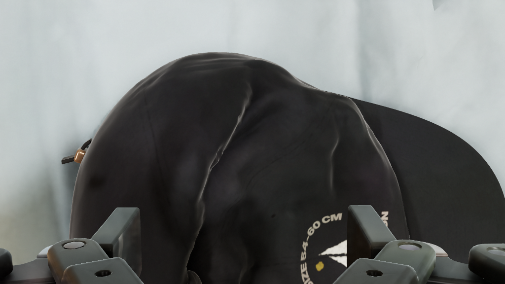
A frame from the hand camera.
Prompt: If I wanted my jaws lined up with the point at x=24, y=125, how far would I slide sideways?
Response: left: 12.1 cm

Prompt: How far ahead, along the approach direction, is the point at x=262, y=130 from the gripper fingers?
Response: 9.9 cm

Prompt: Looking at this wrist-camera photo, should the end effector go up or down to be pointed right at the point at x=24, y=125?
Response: up

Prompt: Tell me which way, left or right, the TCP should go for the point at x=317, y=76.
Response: right

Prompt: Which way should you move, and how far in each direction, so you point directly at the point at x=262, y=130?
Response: right: 0.7 cm, then up: 2.0 cm

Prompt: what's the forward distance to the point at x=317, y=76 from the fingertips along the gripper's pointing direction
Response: 17.4 cm

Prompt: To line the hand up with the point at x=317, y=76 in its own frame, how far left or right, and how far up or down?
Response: right: 4.2 cm, then up: 4.2 cm

